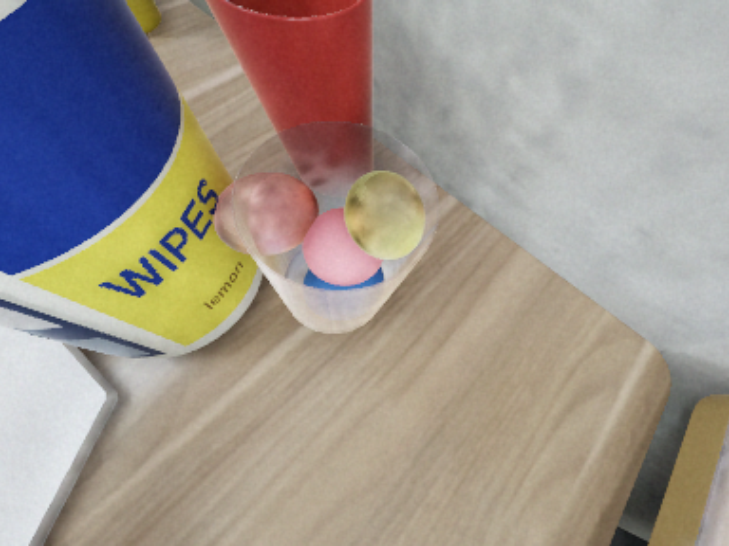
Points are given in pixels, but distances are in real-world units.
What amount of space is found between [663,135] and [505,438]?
187 millimetres

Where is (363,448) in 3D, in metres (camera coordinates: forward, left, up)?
(0.179, -0.002, -0.103)

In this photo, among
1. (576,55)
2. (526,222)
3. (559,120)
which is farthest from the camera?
(526,222)

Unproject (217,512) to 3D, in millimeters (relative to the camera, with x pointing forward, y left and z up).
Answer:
(171, 73, -126)

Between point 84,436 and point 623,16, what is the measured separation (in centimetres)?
32.3

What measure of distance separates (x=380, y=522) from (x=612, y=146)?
24.0 cm

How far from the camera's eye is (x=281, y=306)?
0.214 metres

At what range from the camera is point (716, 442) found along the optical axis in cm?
14.2

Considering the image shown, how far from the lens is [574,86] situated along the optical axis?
14.0 cm

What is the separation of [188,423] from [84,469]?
50 mm

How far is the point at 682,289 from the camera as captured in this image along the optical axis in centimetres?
16.1

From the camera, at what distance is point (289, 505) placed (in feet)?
0.558

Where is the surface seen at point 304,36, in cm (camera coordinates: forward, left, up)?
(13.4, 2.3, 10.1)

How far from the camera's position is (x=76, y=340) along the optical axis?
15.0cm

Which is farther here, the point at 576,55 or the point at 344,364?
the point at 344,364

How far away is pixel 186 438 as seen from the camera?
185 millimetres

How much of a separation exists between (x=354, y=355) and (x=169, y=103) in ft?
0.508

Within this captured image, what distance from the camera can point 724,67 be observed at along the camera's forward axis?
9.7cm

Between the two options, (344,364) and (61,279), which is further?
(344,364)

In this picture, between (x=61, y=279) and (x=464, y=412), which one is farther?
(x=464, y=412)

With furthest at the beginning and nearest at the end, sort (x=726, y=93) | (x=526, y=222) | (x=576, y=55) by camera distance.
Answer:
1. (x=526, y=222)
2. (x=576, y=55)
3. (x=726, y=93)

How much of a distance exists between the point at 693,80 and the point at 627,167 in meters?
0.045

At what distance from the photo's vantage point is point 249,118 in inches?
11.08
